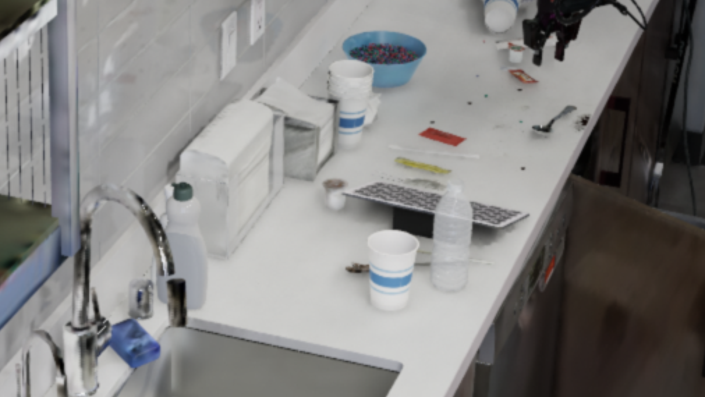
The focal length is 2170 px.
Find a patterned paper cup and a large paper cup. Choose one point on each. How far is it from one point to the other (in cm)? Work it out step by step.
Patterned paper cup: at (496, 6), depth ≈ 472.4 cm
Large paper cup: at (385, 270), depth ≈ 363.8 cm
Difference in the image plane ≈ 59.6 cm
Depth difference = 472.4 - 363.8 = 108.6 cm
Distance = √(difference in the image plane² + depth difference²) = √(59.6² + 108.6²) = 123.9 cm
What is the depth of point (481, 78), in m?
4.539
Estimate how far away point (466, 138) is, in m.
4.280
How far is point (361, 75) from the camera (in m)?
4.221
